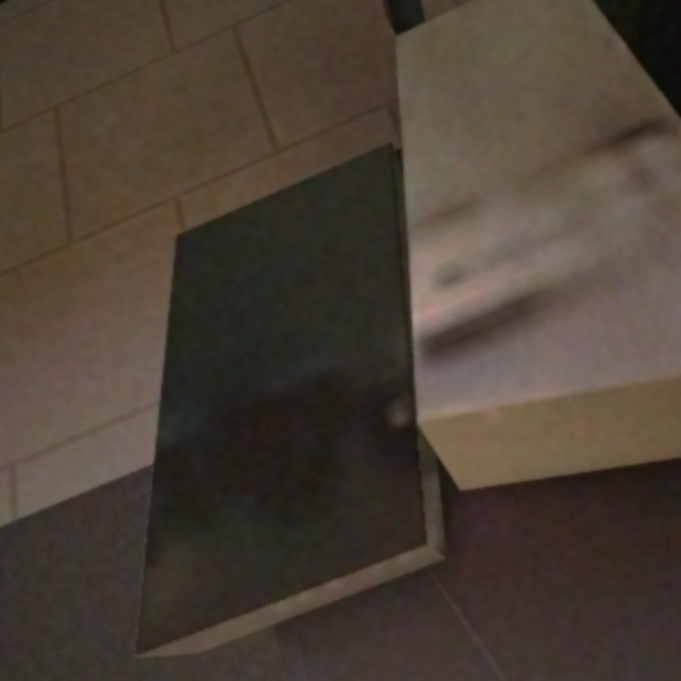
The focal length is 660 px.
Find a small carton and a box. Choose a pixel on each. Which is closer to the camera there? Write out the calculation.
Small carton: pixel (678, 347), depth: about 13.4 cm
Box: pixel (275, 460), depth: about 19.1 cm
Compare the depths: 13.4 < 19.1
Closer to the camera: small carton
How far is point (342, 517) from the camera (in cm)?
17.9
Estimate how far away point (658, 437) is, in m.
0.175
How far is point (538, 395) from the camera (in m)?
0.137
